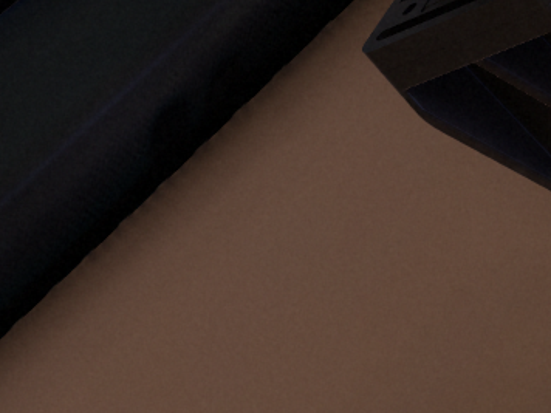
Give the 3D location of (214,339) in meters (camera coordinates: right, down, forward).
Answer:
(-0.013, 0.029, 0.652)

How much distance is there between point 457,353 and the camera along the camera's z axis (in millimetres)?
635

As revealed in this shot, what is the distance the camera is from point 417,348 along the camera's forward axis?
639 millimetres

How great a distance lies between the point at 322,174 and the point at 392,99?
0.03 metres

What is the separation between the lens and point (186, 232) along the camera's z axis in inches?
26.74

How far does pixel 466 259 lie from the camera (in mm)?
656

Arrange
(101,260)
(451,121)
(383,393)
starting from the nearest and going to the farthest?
1. (451,121)
2. (383,393)
3. (101,260)

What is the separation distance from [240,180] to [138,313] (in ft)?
0.15

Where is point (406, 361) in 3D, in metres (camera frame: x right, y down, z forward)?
(0.028, 0.033, 0.636)

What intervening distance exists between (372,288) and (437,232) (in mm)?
21

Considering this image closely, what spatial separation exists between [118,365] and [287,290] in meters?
0.04

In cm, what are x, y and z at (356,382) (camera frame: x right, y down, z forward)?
(1.7, 3.8, 63.4)

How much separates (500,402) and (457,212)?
0.200 ft

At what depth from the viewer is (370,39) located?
1.851 feet

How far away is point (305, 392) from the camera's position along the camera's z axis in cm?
63.5

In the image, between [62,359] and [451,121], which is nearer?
[451,121]

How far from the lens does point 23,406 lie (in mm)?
647

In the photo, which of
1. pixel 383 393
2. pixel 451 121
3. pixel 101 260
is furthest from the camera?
pixel 101 260

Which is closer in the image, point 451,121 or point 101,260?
point 451,121

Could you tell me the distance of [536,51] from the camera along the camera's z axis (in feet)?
1.83

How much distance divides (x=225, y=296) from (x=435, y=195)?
0.05 metres

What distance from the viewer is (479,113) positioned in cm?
57.4

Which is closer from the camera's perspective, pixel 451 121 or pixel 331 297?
pixel 451 121
